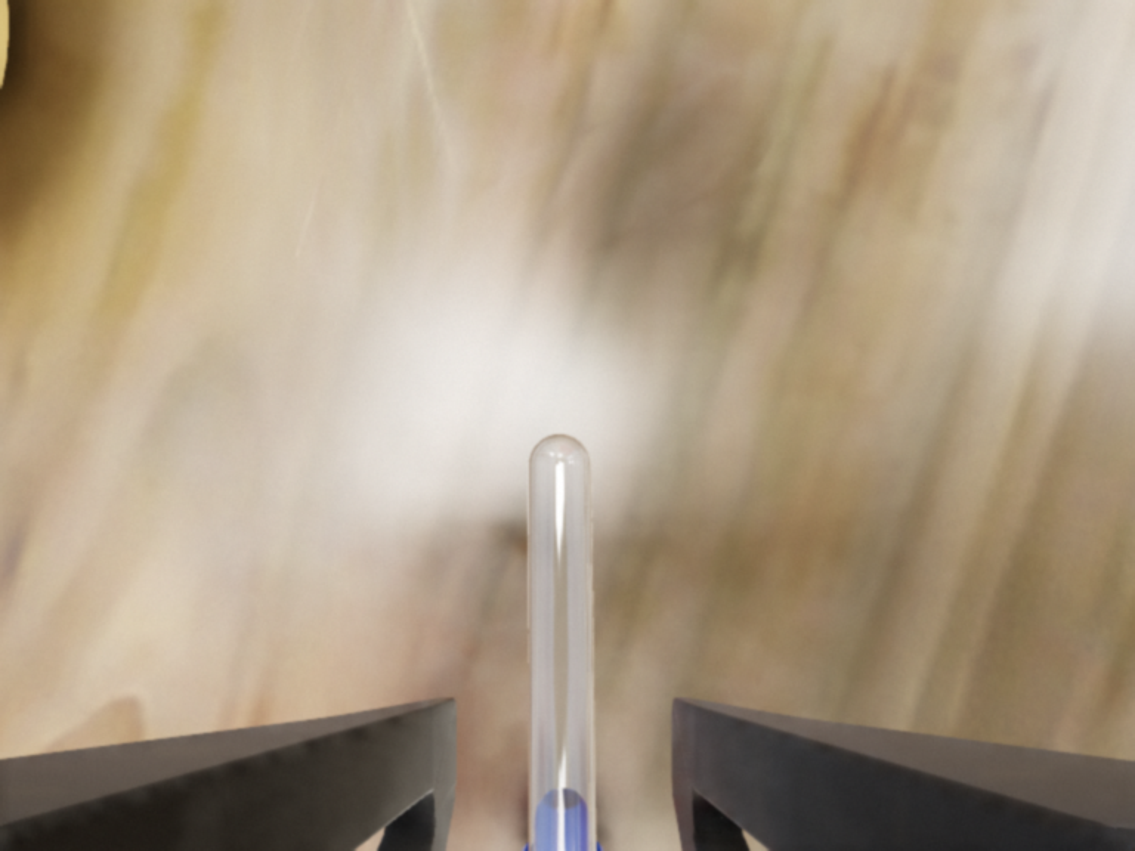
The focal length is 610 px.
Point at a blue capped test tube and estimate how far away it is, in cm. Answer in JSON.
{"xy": [556, 674], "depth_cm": 10.3}
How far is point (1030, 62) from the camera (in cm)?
11.5
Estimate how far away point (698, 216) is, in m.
0.115
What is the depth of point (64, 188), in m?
0.115
